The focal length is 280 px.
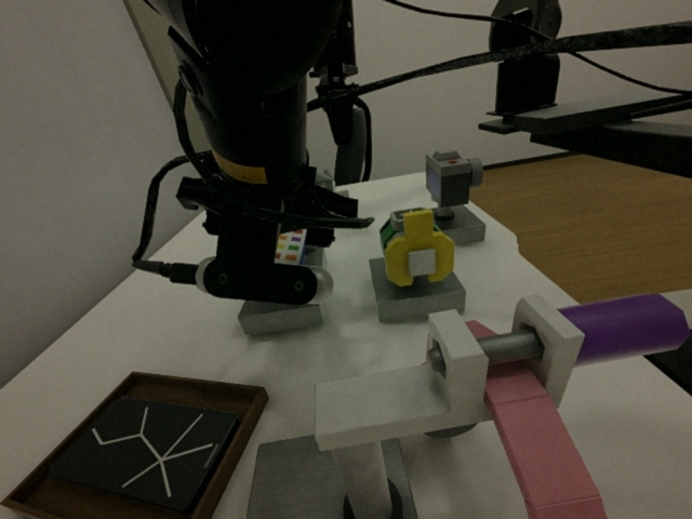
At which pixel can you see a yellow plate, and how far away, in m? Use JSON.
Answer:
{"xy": [441, 244], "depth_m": 0.235}

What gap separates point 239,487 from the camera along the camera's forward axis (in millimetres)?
177

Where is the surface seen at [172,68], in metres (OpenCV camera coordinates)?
(-0.579, -0.637, 0.942)

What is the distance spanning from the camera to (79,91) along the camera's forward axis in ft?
1.553

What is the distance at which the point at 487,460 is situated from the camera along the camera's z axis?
16.8 cm

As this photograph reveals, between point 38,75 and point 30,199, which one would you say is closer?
point 30,199

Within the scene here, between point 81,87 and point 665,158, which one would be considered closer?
point 665,158

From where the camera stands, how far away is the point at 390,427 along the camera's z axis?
0.280 feet

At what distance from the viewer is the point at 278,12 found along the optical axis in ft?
0.302

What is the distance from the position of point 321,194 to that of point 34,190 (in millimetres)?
425

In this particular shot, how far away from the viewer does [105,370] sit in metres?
0.286

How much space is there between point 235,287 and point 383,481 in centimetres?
12.2

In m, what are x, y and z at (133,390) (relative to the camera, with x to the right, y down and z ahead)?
(-0.189, 0.117, 0.251)

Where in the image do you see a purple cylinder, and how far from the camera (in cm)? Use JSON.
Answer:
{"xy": [630, 325], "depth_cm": 7.8}

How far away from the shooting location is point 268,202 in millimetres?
177

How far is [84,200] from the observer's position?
45.3 centimetres

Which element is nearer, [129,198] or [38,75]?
[38,75]

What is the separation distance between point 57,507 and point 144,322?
0.645 ft

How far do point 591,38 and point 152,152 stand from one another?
2.460 feet
